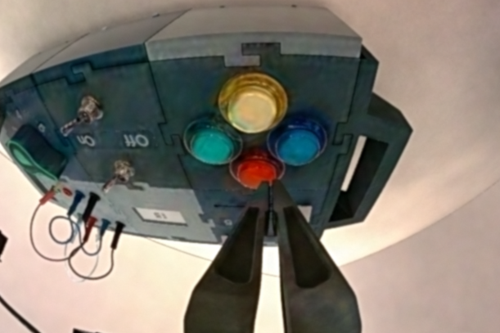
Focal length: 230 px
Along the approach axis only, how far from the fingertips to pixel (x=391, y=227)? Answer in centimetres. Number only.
10.5
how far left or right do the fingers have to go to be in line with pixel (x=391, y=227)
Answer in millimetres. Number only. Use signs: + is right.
246
